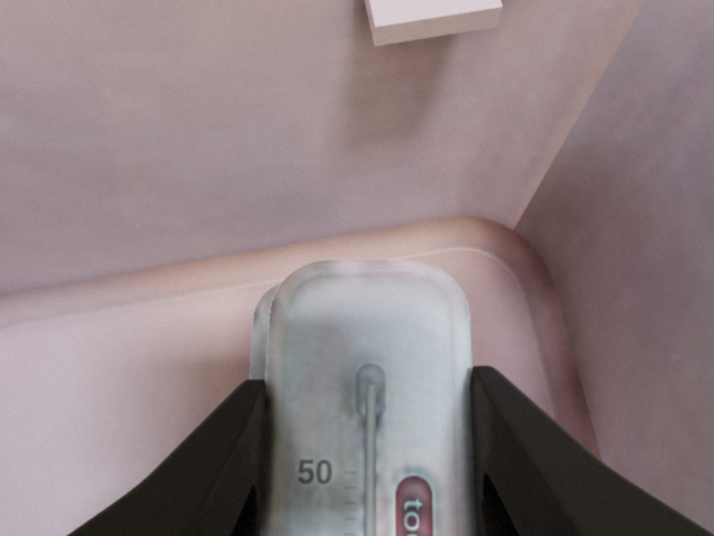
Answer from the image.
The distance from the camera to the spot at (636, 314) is 0.135 meters.
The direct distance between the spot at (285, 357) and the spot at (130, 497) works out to 0.039 meters.
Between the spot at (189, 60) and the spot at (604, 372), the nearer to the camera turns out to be the spot at (189, 60).
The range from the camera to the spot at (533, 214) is 0.167 meters.
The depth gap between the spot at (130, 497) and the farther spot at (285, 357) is 0.037 meters.
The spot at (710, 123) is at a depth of 0.102 meters.
